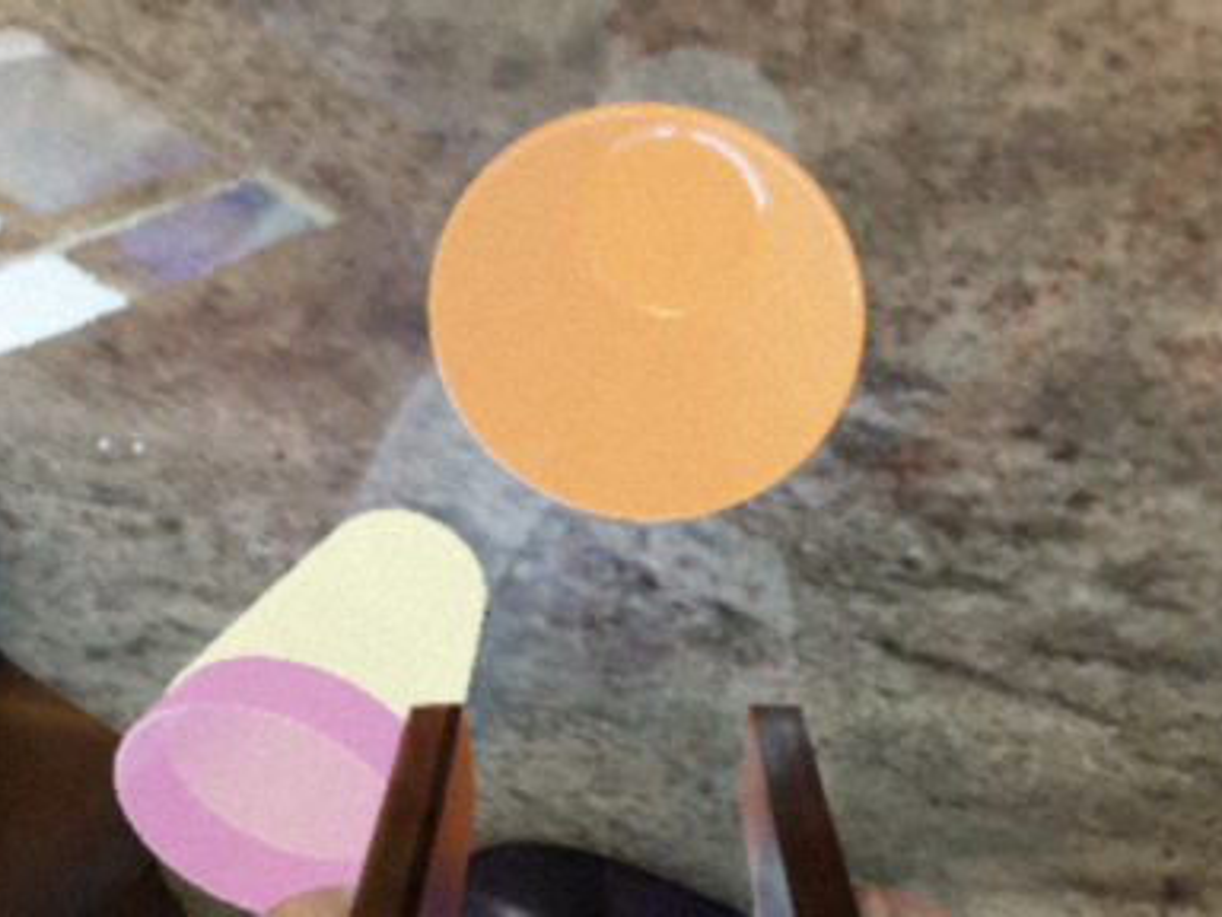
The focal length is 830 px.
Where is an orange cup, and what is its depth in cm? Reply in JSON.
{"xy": [587, 240], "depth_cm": 22.3}
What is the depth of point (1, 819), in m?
0.33
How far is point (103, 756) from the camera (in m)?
0.35
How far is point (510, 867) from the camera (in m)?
0.34
